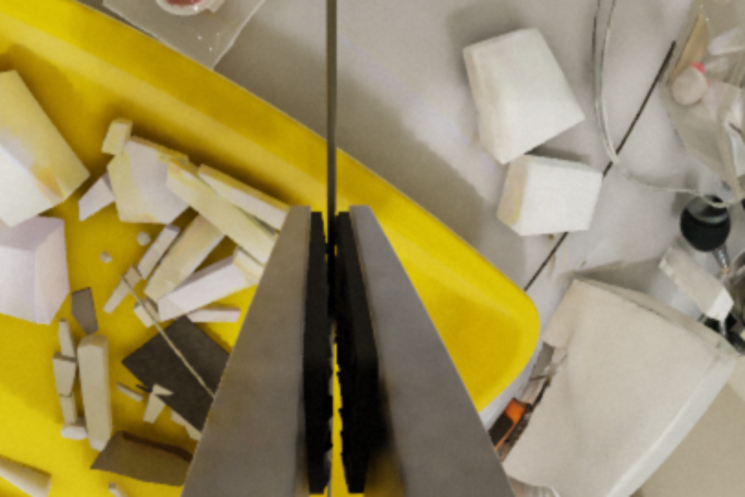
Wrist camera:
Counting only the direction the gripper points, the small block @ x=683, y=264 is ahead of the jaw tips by 3.7 inches.
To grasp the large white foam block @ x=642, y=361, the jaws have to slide right.
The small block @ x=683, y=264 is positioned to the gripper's right.
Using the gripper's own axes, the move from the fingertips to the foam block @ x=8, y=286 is 4.3 inches to the left, 0.7 inches down and 0.9 inches forward.
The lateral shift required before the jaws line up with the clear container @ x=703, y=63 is 7.1 inches to the right.
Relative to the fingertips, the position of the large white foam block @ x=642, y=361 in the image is lower.
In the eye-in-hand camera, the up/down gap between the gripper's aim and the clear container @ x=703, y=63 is 3.0 inches up.
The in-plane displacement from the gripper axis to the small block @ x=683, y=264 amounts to 9.3 inches to the right and 1.7 inches down.
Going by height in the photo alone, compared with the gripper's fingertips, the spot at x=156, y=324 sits lower.
